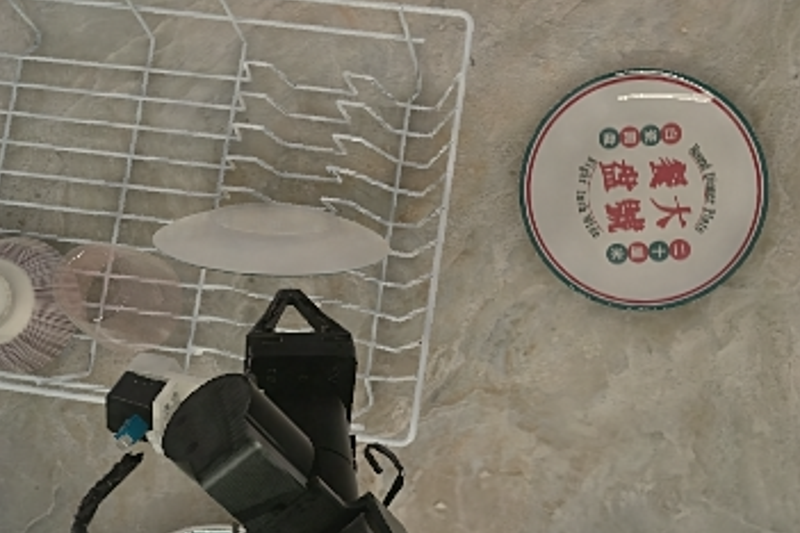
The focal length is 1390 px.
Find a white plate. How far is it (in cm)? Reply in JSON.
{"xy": [292, 231], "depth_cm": 104.2}
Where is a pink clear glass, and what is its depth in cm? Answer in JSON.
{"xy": [103, 276], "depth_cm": 104.7}
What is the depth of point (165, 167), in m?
1.178
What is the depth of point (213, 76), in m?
1.156
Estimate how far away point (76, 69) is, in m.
1.200
